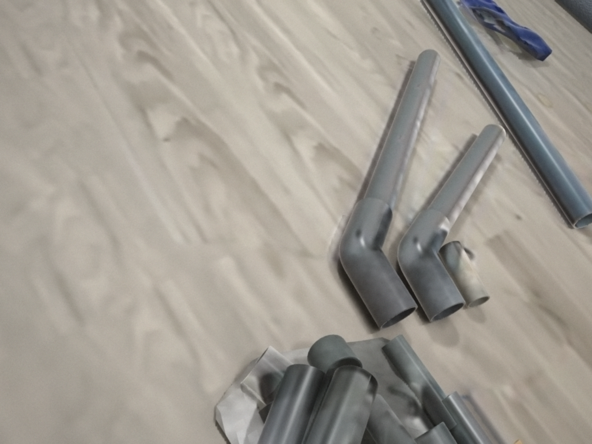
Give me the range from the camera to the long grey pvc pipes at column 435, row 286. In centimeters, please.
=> roughly 59.0 cm
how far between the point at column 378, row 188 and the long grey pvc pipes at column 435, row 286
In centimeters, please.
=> roughly 12.8 cm
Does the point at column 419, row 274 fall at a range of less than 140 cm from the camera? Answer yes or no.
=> yes
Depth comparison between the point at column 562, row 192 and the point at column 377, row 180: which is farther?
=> the point at column 562, row 192
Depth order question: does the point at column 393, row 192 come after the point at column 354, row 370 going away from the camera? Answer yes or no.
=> yes
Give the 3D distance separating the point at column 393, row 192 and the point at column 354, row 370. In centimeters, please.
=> roughly 26.6 cm
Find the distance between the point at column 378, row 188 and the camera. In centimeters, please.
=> roughly 65.1 cm
